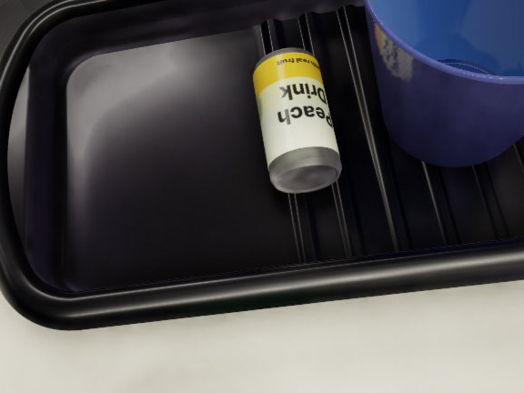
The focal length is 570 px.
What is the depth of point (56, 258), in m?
0.24
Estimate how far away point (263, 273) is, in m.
0.19
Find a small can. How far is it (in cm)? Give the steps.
Location: (307, 122)
Edge pixels: (281, 49), (309, 191)
Size in the image = sqrt((309 - 281)^2 + (191 - 49)^2) = 145 px
True size ≈ 5.8 cm
Depth = focal length * true size / size in the image = 570 * 5.8 / 145 = 22.8 cm
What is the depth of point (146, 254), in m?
0.23
